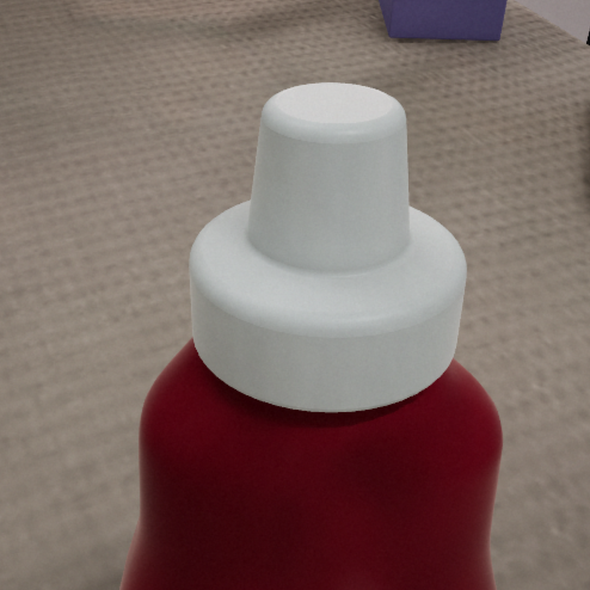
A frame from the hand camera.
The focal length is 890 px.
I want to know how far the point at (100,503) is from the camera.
28.0 cm
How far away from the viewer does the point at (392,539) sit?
13.1 cm
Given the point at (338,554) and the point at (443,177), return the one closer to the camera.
The point at (338,554)
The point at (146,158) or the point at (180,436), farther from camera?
The point at (146,158)
